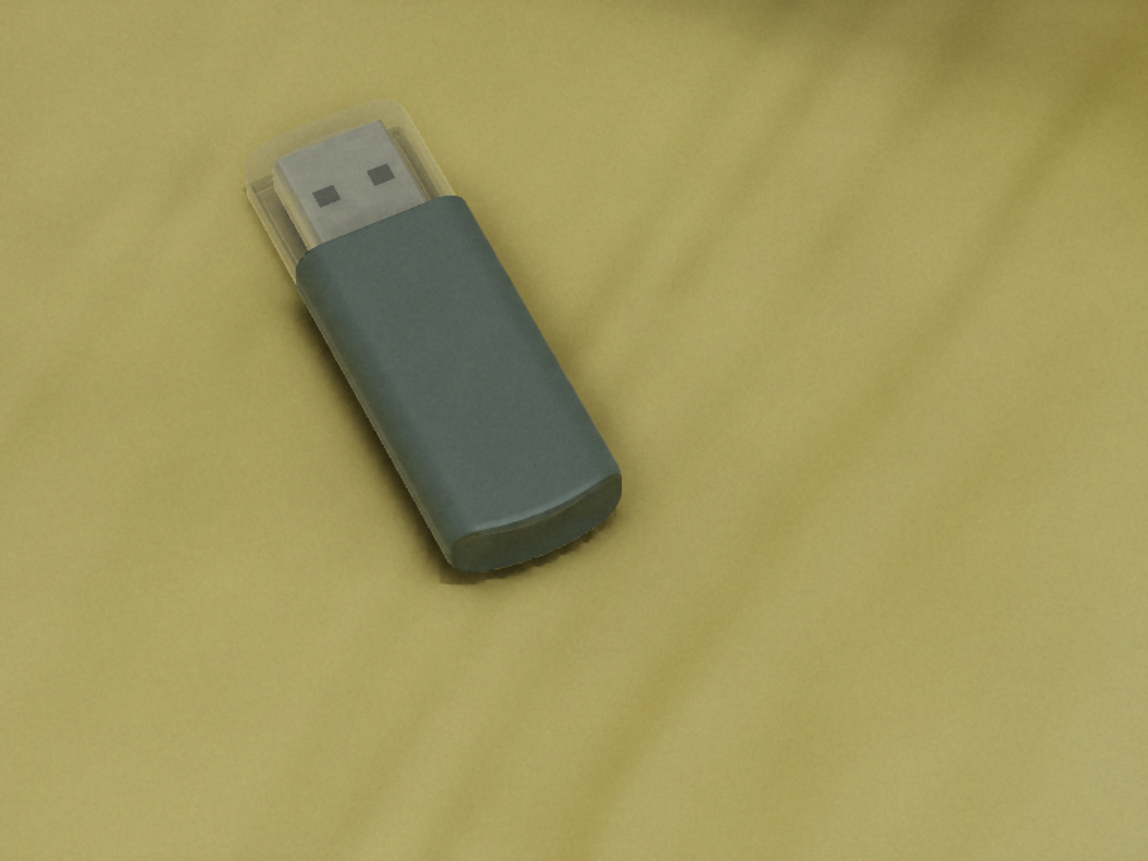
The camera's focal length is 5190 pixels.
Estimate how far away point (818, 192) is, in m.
0.529
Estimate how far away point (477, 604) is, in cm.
50.3
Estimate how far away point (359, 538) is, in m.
0.508
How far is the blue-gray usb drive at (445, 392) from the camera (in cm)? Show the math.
True span ≈ 1.9 cm
Edge pixels: (375, 431), (545, 337)
Span in the image = √((545 - 375)² + (431 - 337)²) = 194 px
Distance = focal length · true span / span in the image = 5190 · 1.9 / 194 = 50.8 cm
